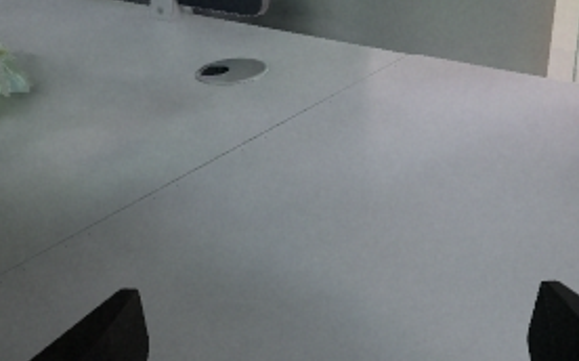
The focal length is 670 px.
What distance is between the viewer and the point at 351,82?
606 mm

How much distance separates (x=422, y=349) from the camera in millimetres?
303

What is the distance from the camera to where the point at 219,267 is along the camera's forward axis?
14.81 inches

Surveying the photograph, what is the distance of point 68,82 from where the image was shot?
66.8 cm

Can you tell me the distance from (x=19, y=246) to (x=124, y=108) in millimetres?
210

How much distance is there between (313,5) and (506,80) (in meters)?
0.403

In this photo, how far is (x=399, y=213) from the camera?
40.8cm

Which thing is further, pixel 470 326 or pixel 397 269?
pixel 397 269

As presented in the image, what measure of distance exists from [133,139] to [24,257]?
158 millimetres

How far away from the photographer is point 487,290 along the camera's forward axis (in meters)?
0.335

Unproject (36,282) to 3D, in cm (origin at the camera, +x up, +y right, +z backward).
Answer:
(-5.7, -13.9, -38.1)

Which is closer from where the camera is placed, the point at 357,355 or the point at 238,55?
the point at 357,355

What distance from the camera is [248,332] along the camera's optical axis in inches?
12.83

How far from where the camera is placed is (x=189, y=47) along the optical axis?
29.02 inches

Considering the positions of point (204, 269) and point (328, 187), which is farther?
point (328, 187)

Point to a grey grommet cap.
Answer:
(236,68)

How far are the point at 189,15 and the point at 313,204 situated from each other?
49.2cm

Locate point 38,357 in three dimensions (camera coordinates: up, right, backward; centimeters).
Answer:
(-2.3, -3.2, -8.9)
